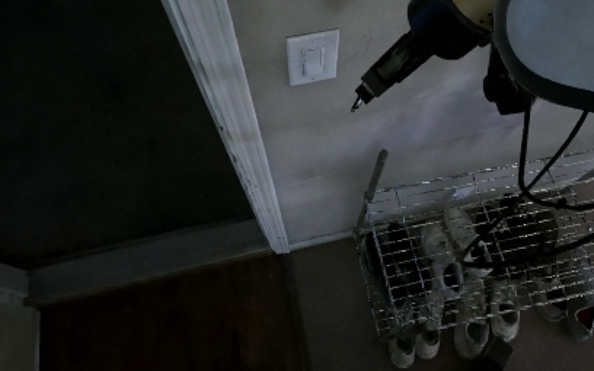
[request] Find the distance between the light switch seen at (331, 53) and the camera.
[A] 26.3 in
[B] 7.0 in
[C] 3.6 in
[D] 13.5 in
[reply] [A]
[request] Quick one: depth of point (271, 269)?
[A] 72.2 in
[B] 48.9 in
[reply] [A]
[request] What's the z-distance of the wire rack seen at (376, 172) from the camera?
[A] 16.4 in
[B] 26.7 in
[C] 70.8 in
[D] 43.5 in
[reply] [D]
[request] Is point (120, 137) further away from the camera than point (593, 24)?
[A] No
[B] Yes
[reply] [B]
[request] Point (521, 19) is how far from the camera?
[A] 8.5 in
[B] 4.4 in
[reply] [A]
